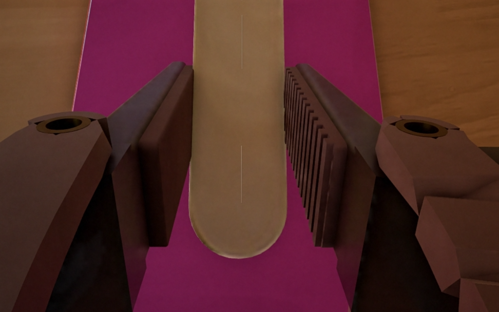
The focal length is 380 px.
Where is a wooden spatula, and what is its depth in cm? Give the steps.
Position in the image: (225, 48)
Endpoints: (192, 129), (284, 129)
Span in the image = 284 - 192 = 92 px
Real span: about 2.6 cm
Distance from the camera = focal length * real span / span in the image = 380 * 2.6 / 92 = 10.7 cm
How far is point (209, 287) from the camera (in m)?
0.150
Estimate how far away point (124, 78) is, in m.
0.179
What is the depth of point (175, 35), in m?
0.187
